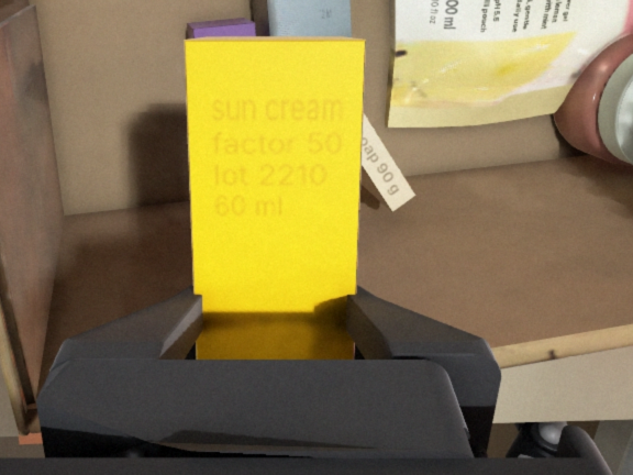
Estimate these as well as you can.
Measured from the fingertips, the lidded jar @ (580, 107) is 36.6 cm away.
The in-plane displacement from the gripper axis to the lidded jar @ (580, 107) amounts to 21.6 cm right and 3.2 cm down.
